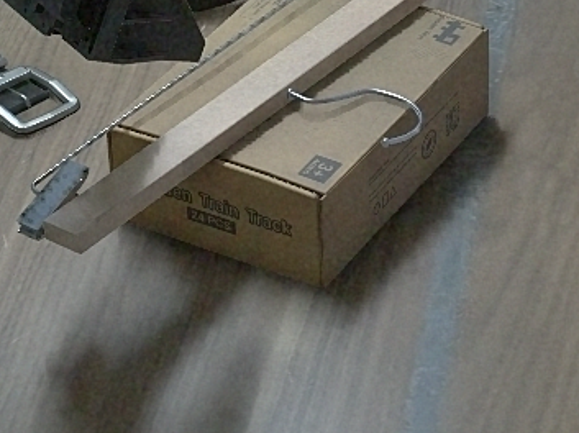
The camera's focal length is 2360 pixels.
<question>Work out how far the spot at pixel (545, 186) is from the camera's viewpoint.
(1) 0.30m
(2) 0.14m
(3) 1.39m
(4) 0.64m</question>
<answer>(3) 1.39m</answer>
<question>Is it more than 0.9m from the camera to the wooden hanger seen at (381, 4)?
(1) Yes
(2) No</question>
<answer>(1) Yes</answer>
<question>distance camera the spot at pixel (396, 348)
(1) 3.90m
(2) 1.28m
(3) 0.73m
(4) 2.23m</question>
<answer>(2) 1.28m</answer>
